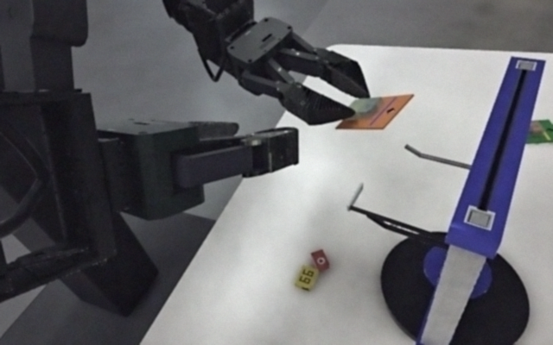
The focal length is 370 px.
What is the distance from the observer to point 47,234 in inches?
28.39

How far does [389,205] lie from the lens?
51.7 centimetres

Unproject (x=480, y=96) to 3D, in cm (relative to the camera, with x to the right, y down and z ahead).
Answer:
(36.6, -13.7, 66.6)

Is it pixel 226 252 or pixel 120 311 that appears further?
pixel 120 311

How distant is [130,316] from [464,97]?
3.053ft

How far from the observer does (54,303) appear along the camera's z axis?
1.030m

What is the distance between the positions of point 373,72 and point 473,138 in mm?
263

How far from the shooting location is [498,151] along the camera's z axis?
253 millimetres

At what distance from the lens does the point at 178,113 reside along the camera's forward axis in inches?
87.52

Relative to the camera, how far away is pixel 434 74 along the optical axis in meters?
0.737

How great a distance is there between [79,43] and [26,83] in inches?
1.30

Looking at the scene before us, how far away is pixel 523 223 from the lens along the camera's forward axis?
1.531 ft

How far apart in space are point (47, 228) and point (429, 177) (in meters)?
0.692

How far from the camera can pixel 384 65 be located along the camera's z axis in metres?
0.789

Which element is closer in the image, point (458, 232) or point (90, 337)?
point (458, 232)

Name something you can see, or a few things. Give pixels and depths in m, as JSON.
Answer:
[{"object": "black hook", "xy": [354, 197], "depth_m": 0.312}, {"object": "red block", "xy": [320, 263], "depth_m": 0.455}, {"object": "rail", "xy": [500, 150], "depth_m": 0.253}, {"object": "orange blister package", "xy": [365, 119], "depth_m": 0.389}, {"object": "yellow block", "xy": [306, 281], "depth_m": 0.443}]

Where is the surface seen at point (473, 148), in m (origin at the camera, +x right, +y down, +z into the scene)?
(0.303, -0.037, 0.574)

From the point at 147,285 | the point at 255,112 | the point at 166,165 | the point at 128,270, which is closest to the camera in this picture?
the point at 166,165
